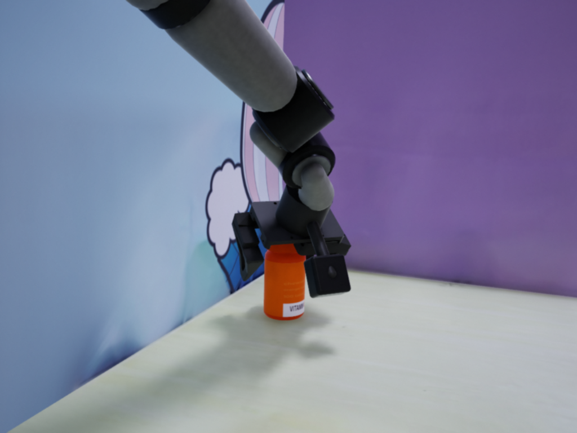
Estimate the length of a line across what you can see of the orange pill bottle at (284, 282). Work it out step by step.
Actual size ≈ 8.6 cm
Edges: (283, 320), (285, 253)
Apparent size = √((285 - 283)² + (320 - 253)²) = 67 px
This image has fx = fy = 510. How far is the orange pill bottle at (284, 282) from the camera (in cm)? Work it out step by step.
Distance = focal length · actual size / apparent size = 510 · 8.6 / 67 = 65.5 cm
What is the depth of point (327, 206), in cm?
56.5
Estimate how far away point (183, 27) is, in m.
0.366
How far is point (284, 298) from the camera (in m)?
0.647
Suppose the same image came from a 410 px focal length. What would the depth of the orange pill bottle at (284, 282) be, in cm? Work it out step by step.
Distance = focal length · actual size / apparent size = 410 · 8.6 / 67 = 52.6 cm
